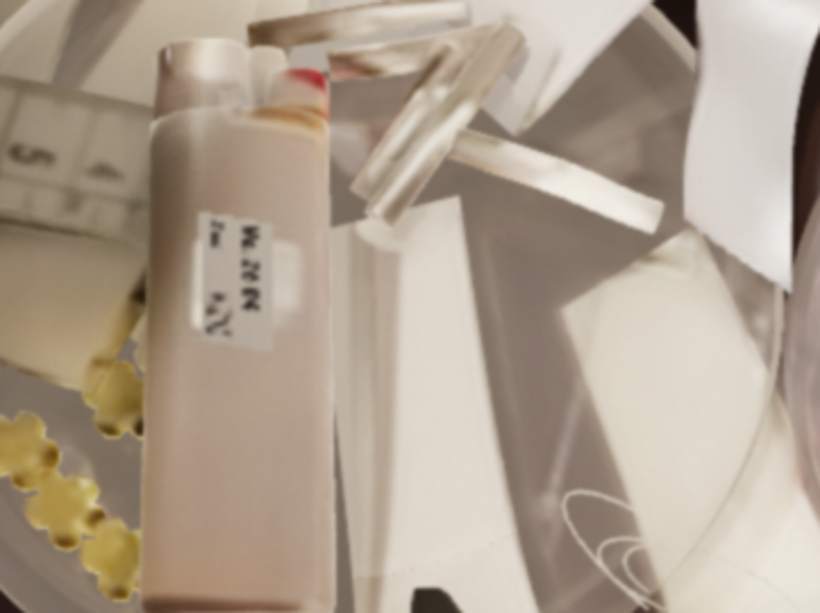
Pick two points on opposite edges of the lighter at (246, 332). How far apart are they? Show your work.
True span ≈ 2.3 cm
Endpoints: (145, 332), (331, 332)
Span in pixels = 331 - 145 = 186 px
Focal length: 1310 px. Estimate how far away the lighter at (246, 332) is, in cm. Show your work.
Distance = focal length * true span / span in pixels = 1310 * 2.3 / 186 = 16.2 cm
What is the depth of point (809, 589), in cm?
17.2
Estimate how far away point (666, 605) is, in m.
0.172
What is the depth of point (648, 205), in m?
0.175
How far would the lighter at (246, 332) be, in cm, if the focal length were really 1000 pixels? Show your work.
Distance = focal length * true span / span in pixels = 1000 * 2.3 / 186 = 12.4 cm
